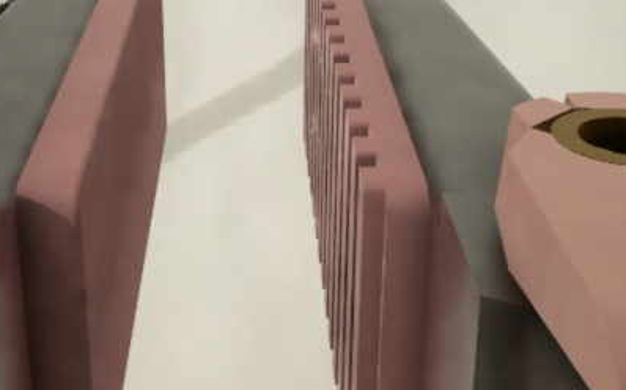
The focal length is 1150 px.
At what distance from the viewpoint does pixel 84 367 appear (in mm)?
57

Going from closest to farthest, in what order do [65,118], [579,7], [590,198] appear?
[590,198]
[65,118]
[579,7]

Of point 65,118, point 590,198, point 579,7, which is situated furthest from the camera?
point 579,7

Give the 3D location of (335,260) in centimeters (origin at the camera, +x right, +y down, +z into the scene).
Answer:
(0.1, 0.4, 7.2)

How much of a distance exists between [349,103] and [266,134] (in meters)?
0.110

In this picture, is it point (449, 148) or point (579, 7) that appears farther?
point (579, 7)

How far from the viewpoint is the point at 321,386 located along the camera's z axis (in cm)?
17.3

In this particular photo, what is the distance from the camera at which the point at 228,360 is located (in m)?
0.173

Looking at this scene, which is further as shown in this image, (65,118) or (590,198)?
(65,118)

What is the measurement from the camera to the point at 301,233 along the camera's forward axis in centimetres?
17.4

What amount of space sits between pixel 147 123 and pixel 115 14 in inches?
0.47

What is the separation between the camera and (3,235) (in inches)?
2.00

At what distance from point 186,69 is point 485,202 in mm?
129

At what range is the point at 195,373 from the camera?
17.2cm

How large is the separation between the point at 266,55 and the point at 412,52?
10.6cm

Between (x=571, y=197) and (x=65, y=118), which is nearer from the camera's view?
(x=571, y=197)

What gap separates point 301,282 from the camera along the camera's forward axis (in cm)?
17.4

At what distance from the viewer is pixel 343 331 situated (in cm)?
6.7

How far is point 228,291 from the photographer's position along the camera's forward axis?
17.3 cm

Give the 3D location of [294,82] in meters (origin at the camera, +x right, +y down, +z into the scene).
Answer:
(-0.003, -0.017, 0.175)

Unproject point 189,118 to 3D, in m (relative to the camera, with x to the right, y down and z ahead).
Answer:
(-0.019, -0.012, 0.174)
